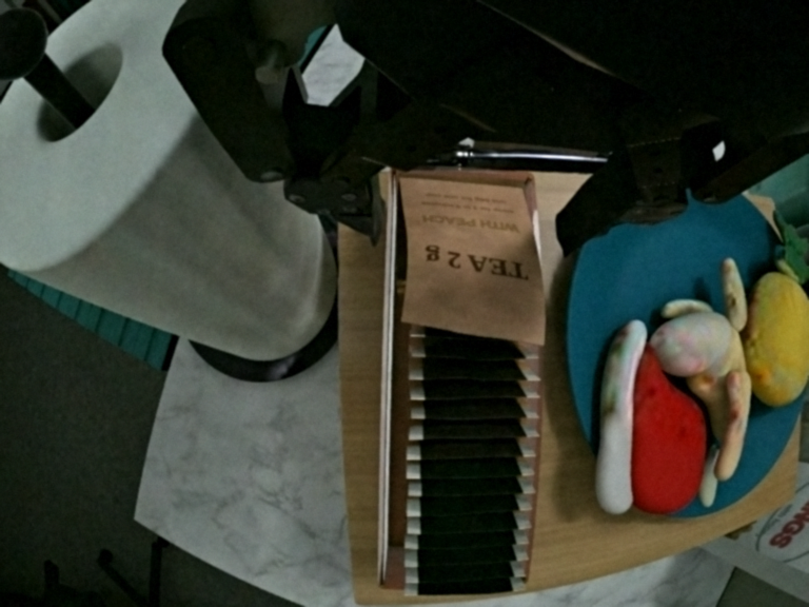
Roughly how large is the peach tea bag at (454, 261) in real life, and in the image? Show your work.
Real size: about 6.4 cm
Edges: (407, 262), (540, 260)
Size in pixels = sqrt((540 - 407)^2 + (262 - 260)^2) = 133 px
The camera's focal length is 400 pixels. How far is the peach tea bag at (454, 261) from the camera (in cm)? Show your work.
Depth = focal length * real size / size in pixels = 400 * 6.4 / 133 = 19.2 cm
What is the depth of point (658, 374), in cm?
20.5
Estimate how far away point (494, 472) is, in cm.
16.8
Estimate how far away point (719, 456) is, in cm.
18.5
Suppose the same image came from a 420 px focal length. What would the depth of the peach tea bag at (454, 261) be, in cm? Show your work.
Depth = focal length * real size / size in pixels = 420 * 6.4 / 133 = 20.2 cm
